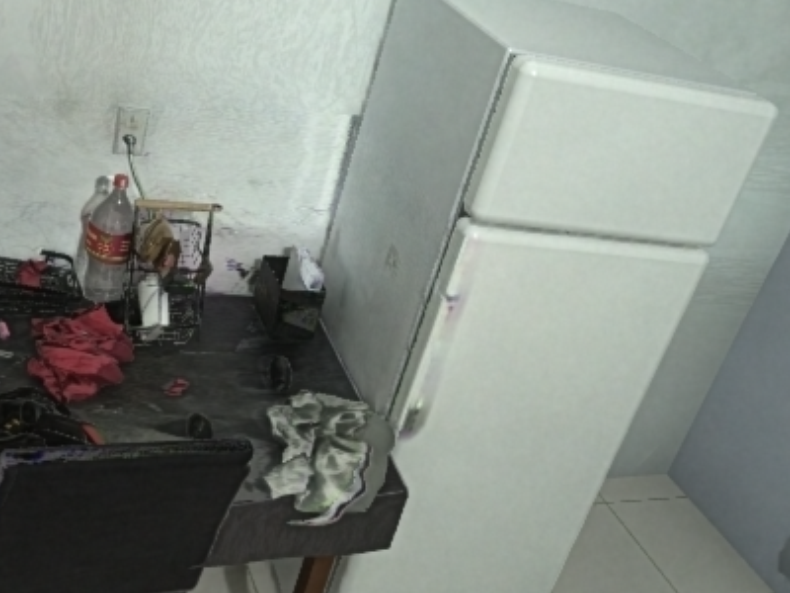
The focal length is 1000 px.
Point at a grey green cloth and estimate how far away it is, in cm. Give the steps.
Location: (338, 465)
Opposite edges: (282, 456), (386, 462)
Size in the image = √((386 - 282)² + (462 - 456)²) = 104 px
Real size ≈ 22.3 cm
Distance = focal length · real size / size in the image = 1000 · 22.3 / 104 = 214.4 cm
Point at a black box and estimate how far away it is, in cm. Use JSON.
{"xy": [291, 311], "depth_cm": 249.3}
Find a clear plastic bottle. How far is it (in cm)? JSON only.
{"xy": [103, 228], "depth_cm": 233.8}
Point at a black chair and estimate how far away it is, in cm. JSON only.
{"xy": [129, 516], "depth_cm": 176.9}
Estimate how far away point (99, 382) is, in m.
2.145
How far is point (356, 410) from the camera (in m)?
2.159
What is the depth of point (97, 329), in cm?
228.3
